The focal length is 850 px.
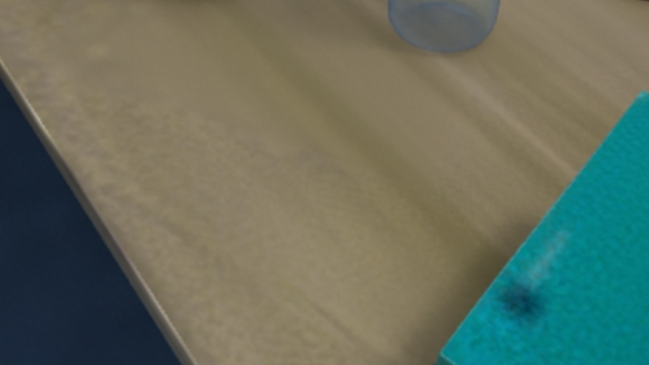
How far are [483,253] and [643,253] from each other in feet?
0.404

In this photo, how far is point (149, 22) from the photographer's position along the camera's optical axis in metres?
0.587

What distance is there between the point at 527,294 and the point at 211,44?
326mm

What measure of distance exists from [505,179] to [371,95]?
0.104 m

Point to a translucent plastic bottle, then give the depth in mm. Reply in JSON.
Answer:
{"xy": [461, 5], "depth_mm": 543}

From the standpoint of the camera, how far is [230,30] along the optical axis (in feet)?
1.916

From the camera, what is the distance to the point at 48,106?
0.522 metres

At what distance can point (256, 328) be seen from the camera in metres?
0.412

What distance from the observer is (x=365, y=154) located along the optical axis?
1.648 feet

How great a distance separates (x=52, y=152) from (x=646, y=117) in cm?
33.4

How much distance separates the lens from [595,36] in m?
0.594

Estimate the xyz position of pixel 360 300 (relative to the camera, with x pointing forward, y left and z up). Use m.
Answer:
(0.426, -0.018, -0.060)

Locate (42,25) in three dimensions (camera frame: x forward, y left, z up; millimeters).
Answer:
(580, 191, 106)

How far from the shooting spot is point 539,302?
0.315 metres

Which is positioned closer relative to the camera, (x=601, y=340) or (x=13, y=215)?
(x=601, y=340)

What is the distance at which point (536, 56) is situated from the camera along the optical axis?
575mm

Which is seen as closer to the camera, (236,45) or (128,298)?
(236,45)

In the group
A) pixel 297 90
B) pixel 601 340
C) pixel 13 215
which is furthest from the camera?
pixel 13 215
